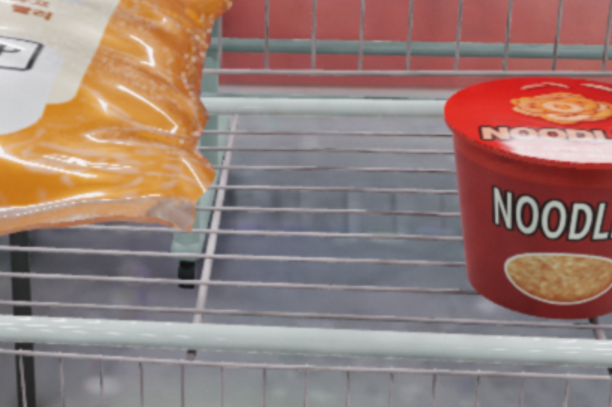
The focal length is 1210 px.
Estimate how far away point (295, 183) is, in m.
2.005
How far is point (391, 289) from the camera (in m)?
0.501
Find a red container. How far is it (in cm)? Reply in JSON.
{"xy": [554, 186], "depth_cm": 44.3}
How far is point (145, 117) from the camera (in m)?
0.210
